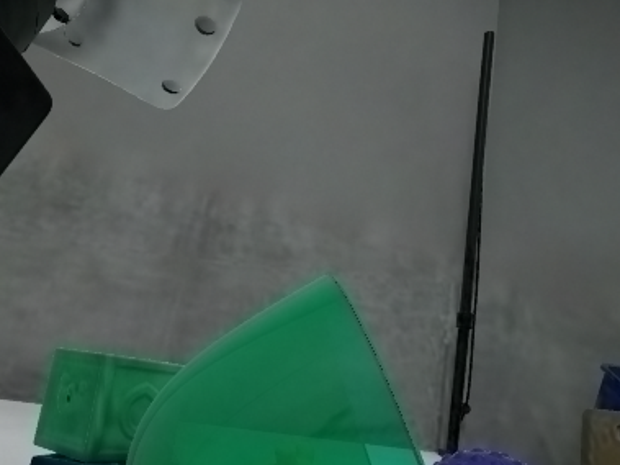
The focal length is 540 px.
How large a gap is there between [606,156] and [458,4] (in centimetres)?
63.9

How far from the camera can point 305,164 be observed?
1286mm

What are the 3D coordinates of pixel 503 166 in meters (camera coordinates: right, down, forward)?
(0.555, -0.178, 1.540)

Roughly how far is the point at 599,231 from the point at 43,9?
168.0 cm

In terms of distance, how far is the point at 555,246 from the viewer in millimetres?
1516

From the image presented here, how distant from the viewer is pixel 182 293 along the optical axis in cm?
115.0

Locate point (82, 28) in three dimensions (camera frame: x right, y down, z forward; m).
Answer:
(-0.079, -0.070, 0.197)

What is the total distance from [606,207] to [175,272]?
125.4 cm

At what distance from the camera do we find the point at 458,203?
1348 mm

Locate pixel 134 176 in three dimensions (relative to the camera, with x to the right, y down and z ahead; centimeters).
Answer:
(-37.8, -11.6, 119.3)

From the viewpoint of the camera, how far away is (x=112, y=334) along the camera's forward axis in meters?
1.099

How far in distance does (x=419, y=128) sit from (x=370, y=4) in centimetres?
35.0

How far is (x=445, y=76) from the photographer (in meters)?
1.432

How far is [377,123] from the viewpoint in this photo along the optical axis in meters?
1.354

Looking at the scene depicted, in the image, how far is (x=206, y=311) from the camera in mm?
1151

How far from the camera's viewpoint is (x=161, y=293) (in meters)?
1.140
